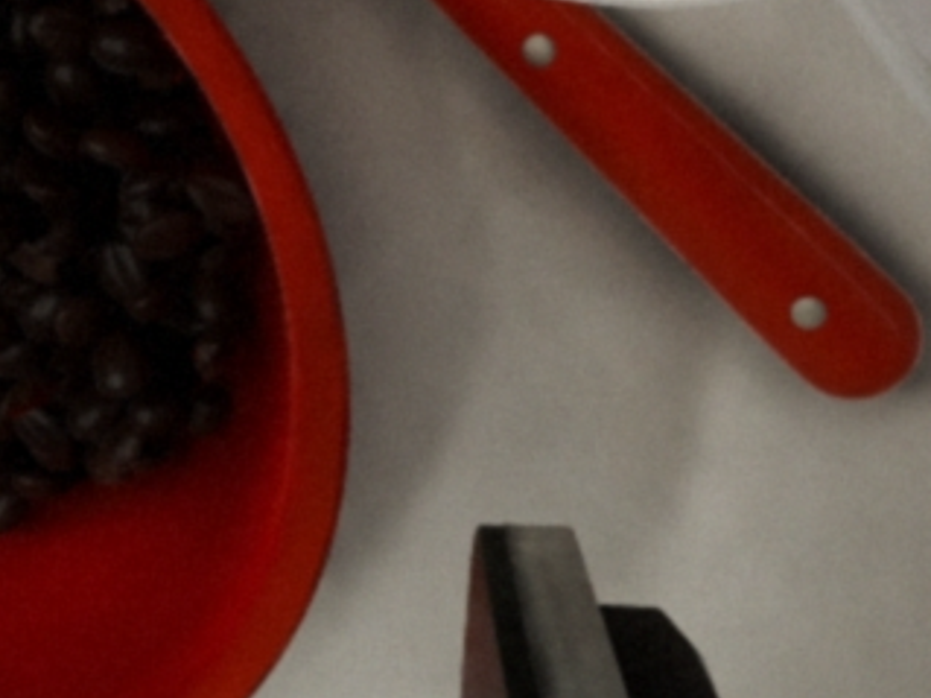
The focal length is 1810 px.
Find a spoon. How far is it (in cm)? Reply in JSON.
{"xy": [520, 30], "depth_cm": 24.1}
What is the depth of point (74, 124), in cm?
25.7
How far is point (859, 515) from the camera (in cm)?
26.2
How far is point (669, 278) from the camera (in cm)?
25.9
